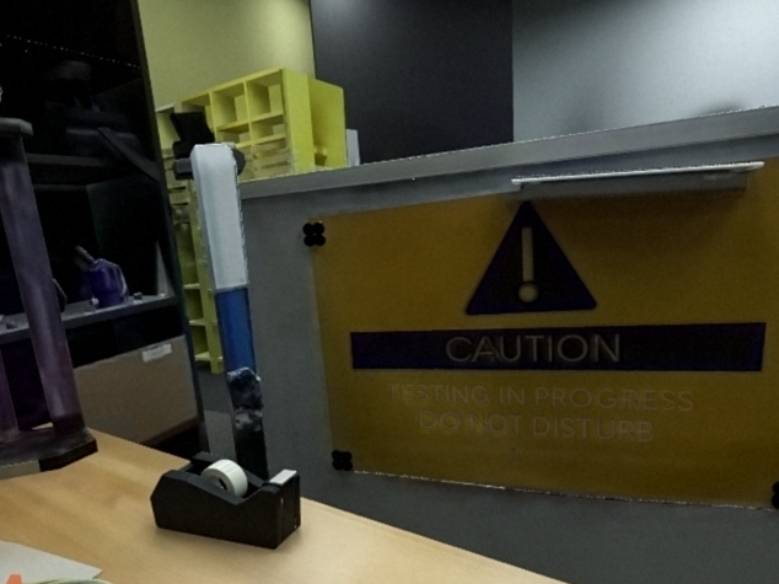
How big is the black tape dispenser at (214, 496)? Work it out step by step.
Physical size: about 14.0 cm
Endpoints: (156, 485), (300, 513)
Size in the image = sqrt((300 - 156)^2 + (513 - 485)^2) = 147 px
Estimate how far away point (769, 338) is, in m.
0.89
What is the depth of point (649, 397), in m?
0.98
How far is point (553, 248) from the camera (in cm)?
99.3
